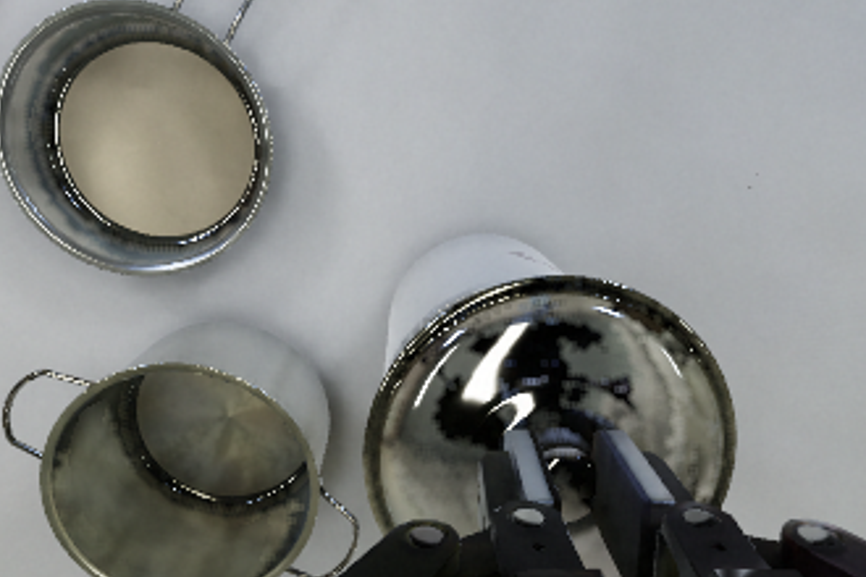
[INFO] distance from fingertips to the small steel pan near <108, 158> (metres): 0.223
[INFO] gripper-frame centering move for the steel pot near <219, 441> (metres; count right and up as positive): -0.124, -0.056
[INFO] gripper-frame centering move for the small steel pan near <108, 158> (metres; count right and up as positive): -0.157, 0.068
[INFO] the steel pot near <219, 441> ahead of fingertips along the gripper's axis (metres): 0.145
